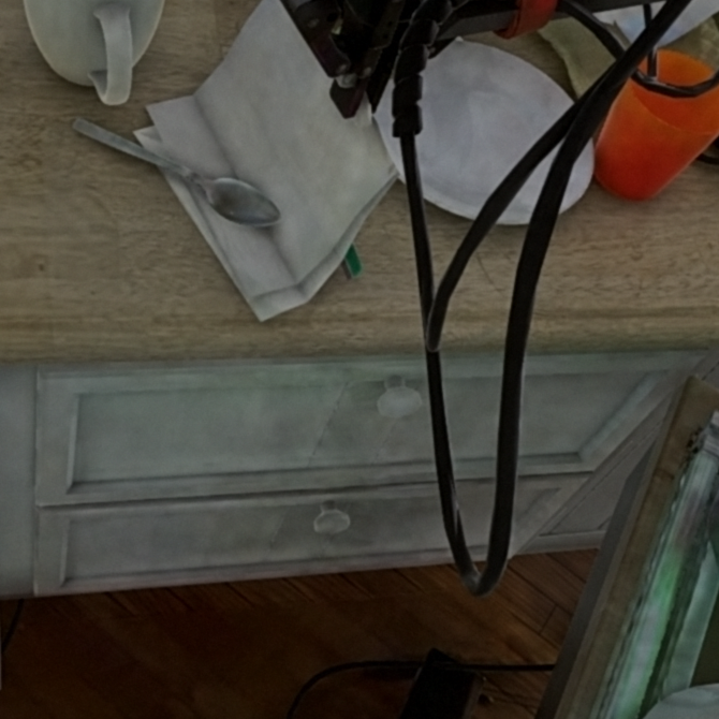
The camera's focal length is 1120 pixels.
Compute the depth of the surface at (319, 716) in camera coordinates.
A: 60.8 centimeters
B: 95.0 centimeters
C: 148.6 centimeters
C: 148.6 centimeters
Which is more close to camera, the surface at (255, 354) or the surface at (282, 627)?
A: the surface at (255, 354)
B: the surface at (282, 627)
A: the surface at (255, 354)
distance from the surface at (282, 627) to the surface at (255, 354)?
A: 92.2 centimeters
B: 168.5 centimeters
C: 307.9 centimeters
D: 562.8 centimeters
A: 92.2 centimeters
